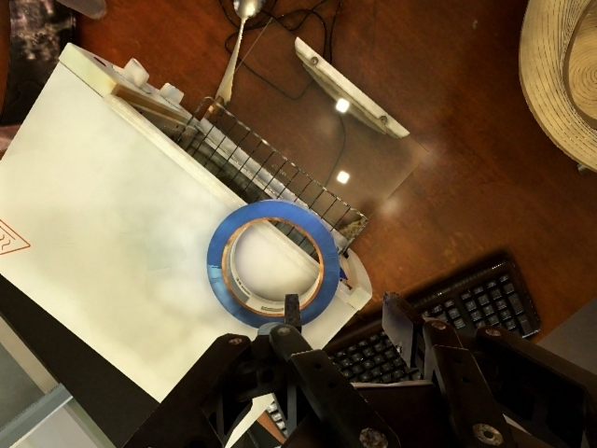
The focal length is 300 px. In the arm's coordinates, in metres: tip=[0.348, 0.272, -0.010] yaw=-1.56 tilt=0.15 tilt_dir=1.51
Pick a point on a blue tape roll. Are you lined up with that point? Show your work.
Blue tape roll: at (326, 247)
Spot straight below the gripper: (335, 271)
Gap right in the picture ≈ -0.007 m
Gap up in the picture ≈ 0.018 m
Picture right, in the arm's axes = (cos(yaw), sin(yaw)) = (cos(-1.56), sin(-1.56)) = (0.011, -1.000)
Picture up, in the arm's axes = (-sin(yaw), cos(yaw)) = (1.000, 0.011)
Move = gap right · picture right + gap up · picture up = -0.007 · (0.011, -1.000) + 0.018 · (1.000, 0.011) = (0.018, 0.007) m
New position = tip + move = (0.348, 0.272) + (0.018, 0.007) = (0.366, 0.279) m
Length of the move = √(0.018² + 0.007²) = 0.019 m
Lined up (within 0.02 m)? 0.019 < 0.02, so yes
